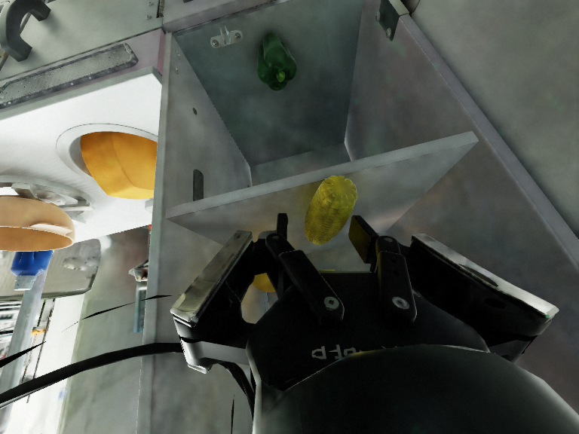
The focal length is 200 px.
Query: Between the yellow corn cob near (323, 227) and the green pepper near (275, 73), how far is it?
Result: 9 inches
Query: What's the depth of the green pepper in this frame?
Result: 10 inches
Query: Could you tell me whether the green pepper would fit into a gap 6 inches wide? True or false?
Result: True
